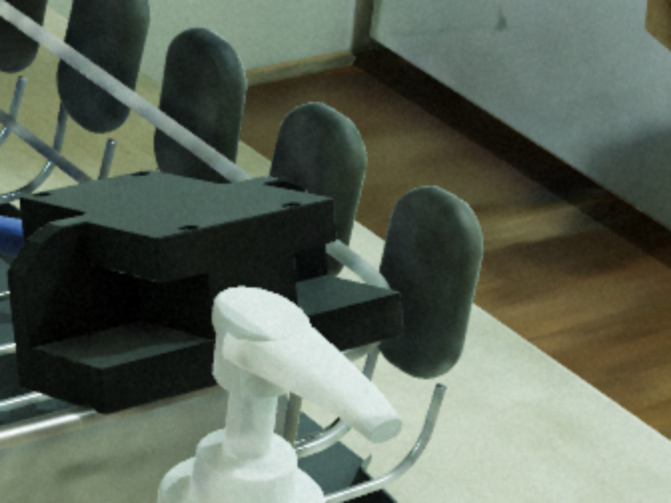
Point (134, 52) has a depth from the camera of 92.2 centimeters.
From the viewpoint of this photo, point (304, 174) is 85.1 centimeters away.
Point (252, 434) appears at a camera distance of 46.6 centimeters.
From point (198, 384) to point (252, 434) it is 24.9 centimeters.
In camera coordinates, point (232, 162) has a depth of 85.1 centimeters.
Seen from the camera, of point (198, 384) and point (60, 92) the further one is point (60, 92).
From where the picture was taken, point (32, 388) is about 72.5 centimeters away.
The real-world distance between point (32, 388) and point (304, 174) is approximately 15.8 centimeters.
